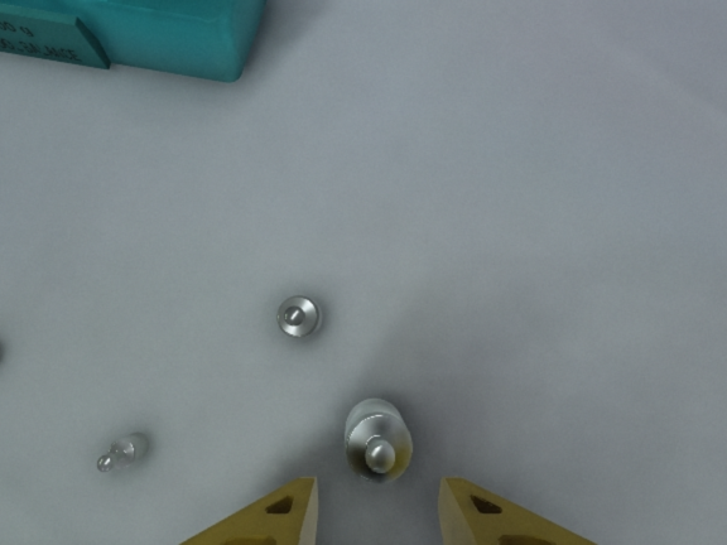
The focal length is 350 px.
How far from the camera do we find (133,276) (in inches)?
4.87

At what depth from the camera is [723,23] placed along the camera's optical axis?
145mm

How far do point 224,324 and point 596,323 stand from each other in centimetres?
13.2

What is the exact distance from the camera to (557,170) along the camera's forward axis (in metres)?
0.134

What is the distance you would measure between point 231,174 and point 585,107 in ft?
0.455

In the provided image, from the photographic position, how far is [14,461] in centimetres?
11.4

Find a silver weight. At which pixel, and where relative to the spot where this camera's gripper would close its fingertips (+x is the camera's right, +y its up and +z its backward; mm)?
(380, 444), offset (1, 12, 0)

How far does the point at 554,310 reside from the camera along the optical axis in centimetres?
12.6

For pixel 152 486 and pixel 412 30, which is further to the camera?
pixel 412 30

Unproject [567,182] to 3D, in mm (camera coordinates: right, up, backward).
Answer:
(77, 34, -134)

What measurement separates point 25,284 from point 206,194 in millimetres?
71

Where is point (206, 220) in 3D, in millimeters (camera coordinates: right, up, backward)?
(-58, 19, -128)

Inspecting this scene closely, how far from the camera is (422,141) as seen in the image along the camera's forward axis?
134mm

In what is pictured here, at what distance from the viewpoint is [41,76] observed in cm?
13.4

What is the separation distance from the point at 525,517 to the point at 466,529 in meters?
0.013

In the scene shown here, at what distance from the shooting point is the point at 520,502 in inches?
4.60

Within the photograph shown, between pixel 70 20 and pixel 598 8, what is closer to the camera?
pixel 70 20
